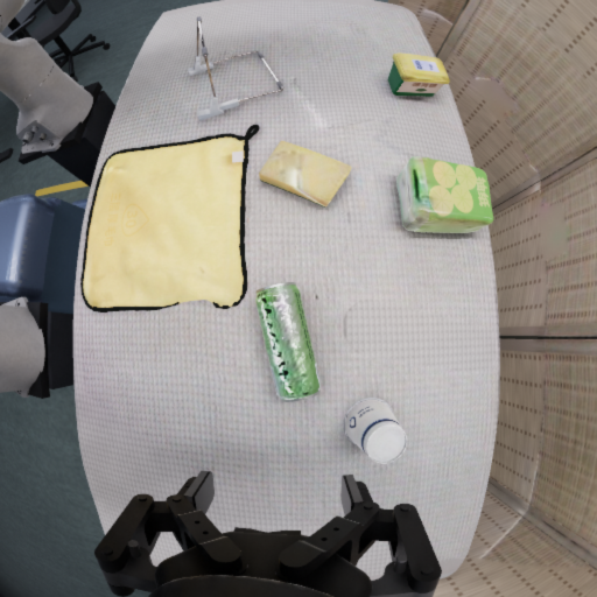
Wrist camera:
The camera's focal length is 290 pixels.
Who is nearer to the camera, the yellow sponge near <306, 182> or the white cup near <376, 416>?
the white cup

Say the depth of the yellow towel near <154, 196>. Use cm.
It's 40.8 cm away.

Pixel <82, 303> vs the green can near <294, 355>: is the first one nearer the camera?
nope

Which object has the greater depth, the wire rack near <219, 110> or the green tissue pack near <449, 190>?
The wire rack.

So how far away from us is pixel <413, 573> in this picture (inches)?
The depth is 2.7 in.

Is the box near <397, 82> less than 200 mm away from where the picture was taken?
nope

